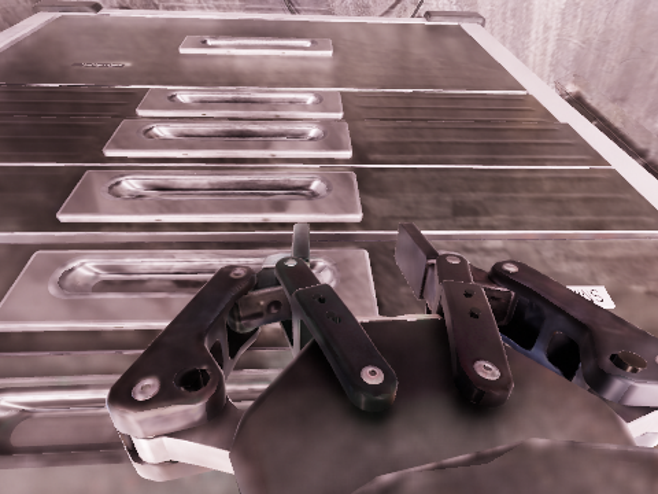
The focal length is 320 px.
* **the drawer at (457, 199) observed depth:** 0.240 metres
* **Euclidean distance the spot at pixel (468, 170) to the drawer at (457, 199):** 0.041 metres
* **the spot at pixel (28, 310) z-depth:** 0.160 metres
